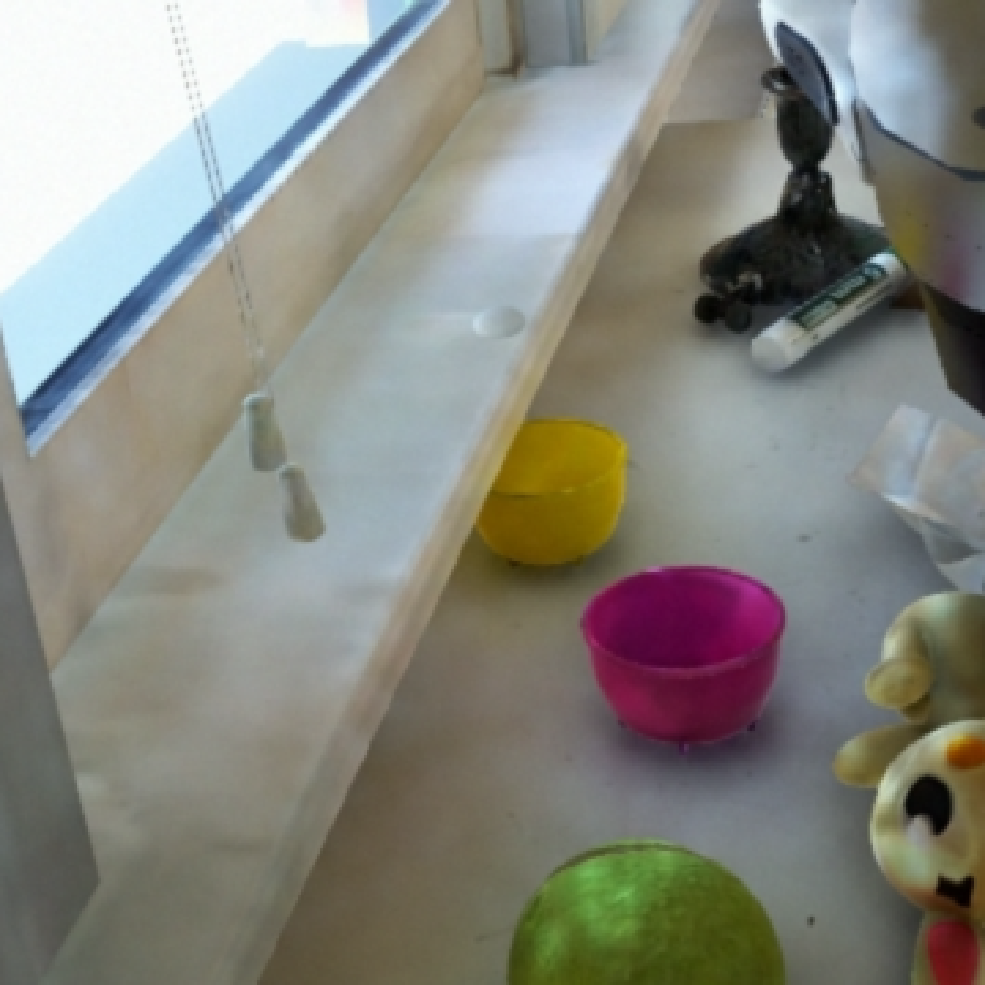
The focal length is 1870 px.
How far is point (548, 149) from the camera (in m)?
0.841
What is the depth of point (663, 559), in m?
0.659
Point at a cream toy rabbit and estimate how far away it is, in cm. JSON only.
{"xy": [969, 710], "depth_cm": 49.5}
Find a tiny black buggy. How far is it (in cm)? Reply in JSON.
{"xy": [742, 288], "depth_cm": 81.6}
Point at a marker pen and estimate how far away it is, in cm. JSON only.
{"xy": [789, 343], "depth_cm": 76.3}
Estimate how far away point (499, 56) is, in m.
0.936
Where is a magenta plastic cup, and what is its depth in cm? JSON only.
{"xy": [704, 688], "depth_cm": 53.8}
